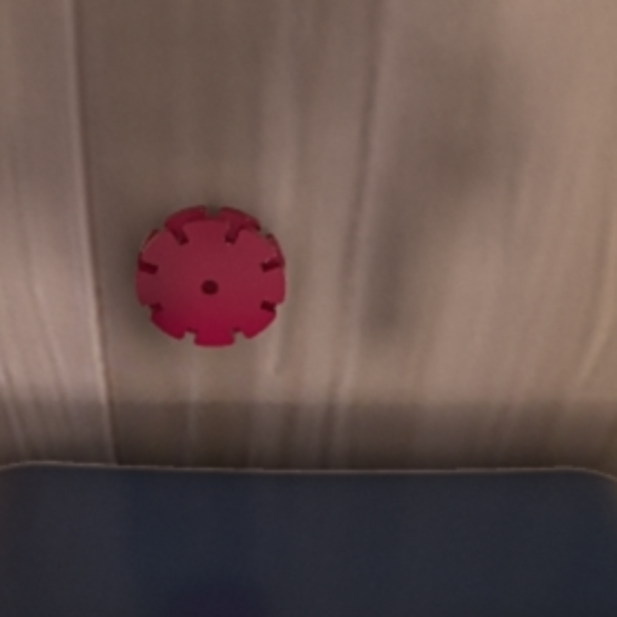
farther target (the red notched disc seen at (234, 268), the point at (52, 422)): point at (52, 422)
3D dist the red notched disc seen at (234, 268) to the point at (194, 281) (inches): 0.4
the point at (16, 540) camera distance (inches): 6.2
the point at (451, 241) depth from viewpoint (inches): 6.3
